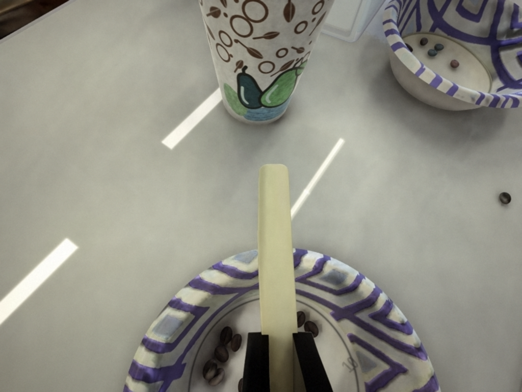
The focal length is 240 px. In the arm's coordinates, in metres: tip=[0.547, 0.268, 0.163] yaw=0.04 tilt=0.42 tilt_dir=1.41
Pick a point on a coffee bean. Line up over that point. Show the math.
Coffee bean: pixel (209, 370)
Where the gripper would land: (262, 328)
Gap right in the image ≈ -0.031 m
Gap up in the image ≈ -0.019 m
Image right, in the arm's axes = (cos(yaw), sin(yaw)) = (cos(0.04), sin(0.04)) = (0.999, 0.040)
Image up, in the arm's axes = (-sin(yaw), cos(yaw)) = (-0.040, 0.999)
Move = gap right × image right + gap up × image up = -0.031 × (0.999, 0.040) + (-0.019) × (-0.040, 0.999) = (-0.030, -0.020) m
Target = tip + move = (0.547, 0.268) + (-0.030, -0.020) = (0.517, 0.248) m
Distance to move = √((-0.030)² + (-0.020)²) = 0.036 m
Lined up before the move (within 0.02 m)? 0.036 ≥ 0.02, so no
